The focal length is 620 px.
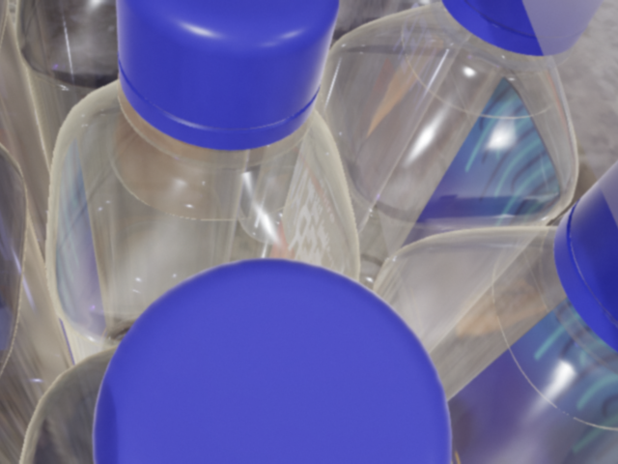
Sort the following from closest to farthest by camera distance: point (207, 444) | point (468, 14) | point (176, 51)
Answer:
1. point (207, 444)
2. point (176, 51)
3. point (468, 14)

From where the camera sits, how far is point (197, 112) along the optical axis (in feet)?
0.276

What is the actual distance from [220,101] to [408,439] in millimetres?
51

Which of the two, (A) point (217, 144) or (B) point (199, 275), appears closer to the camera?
(B) point (199, 275)

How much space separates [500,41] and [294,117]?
50 mm

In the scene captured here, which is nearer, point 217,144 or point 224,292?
point 224,292

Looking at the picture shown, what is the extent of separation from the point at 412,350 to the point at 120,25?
2.31 inches

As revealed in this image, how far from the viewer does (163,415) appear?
48 millimetres

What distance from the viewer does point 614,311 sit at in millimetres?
81

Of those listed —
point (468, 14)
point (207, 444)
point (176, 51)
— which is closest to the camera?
point (207, 444)

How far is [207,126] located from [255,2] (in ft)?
0.059

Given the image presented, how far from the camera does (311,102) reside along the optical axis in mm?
94

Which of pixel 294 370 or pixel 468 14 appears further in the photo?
pixel 468 14

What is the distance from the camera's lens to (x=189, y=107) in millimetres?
84

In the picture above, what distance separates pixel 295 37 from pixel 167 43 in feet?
0.053

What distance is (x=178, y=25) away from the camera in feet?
0.246

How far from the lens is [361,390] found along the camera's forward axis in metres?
0.052

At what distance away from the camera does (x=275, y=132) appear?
0.298ft

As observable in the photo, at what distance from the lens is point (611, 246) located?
7.9 cm

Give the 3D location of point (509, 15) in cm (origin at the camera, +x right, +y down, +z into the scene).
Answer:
(3.7, -3.9, 11.3)

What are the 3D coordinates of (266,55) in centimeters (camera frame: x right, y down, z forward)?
(-0.5, -2.2, 7.7)

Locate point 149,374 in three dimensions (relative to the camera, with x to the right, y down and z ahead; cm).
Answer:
(-1.3, 1.1, 4.9)
